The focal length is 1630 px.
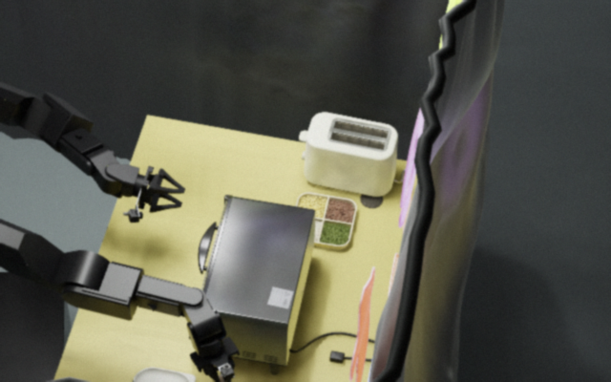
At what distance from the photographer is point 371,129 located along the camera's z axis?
4238 mm

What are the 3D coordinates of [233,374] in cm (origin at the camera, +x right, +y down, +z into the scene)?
(-16.1, 41.1, 365.4)

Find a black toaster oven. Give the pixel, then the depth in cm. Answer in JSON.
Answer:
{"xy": [242, 277], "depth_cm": 387.9}

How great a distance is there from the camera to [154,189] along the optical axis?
3.974m

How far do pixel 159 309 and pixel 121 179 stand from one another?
1.365ft

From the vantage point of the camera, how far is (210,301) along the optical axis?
151.00 inches

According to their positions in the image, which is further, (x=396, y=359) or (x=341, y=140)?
(x=341, y=140)

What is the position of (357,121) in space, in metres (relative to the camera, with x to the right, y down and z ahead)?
(0.135, -0.180, 4.242)

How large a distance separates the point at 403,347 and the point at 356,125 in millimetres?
2048

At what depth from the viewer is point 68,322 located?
476.3cm

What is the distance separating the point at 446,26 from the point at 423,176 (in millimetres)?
309

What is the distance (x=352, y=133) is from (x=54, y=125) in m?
0.761

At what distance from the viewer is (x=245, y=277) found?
3879 millimetres

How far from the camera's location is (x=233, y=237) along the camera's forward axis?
395.1cm

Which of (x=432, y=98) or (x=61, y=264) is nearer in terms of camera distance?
(x=432, y=98)

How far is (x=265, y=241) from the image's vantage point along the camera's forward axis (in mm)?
3946

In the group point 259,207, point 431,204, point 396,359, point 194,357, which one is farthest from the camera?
point 259,207

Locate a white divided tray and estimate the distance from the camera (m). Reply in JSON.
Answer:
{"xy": [303, 195], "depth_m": 4.273}

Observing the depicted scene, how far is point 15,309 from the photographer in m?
4.645
